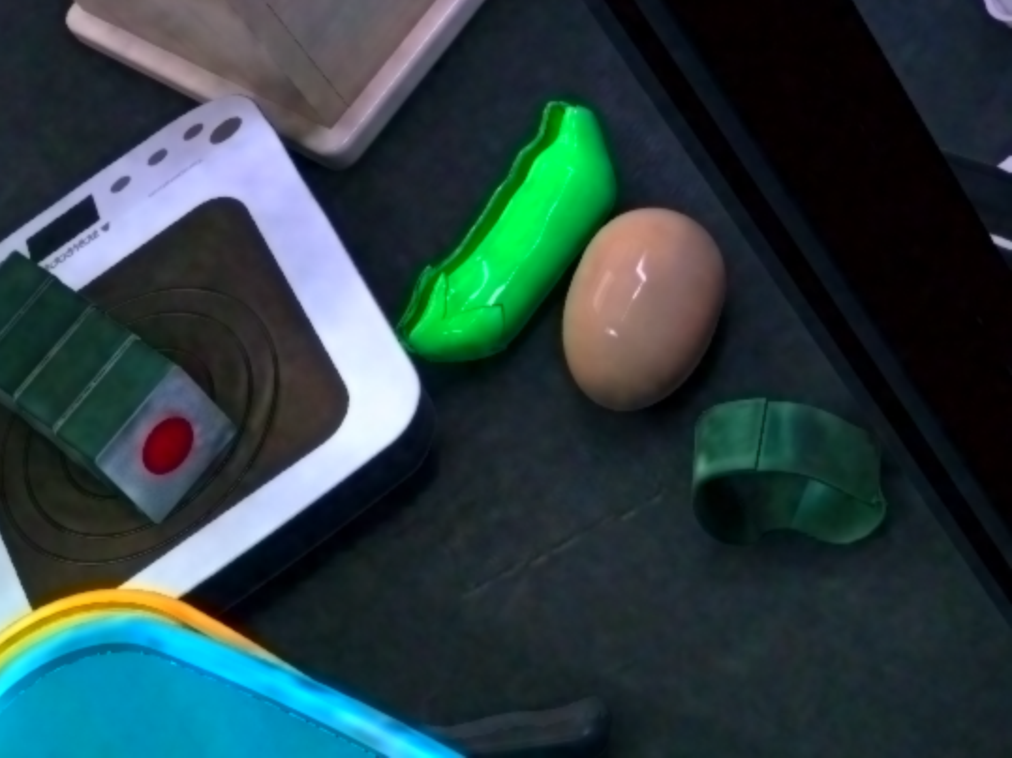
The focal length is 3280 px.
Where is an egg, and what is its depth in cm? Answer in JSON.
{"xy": [665, 278], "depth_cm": 92.4}
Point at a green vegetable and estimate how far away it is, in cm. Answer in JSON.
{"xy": [474, 327], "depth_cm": 96.6}
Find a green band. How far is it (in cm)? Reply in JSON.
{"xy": [757, 477], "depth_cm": 91.5}
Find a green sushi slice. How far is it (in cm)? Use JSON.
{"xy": [53, 316], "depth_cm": 97.6}
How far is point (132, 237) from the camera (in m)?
1.037
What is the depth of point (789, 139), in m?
0.371
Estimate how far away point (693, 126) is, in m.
0.380
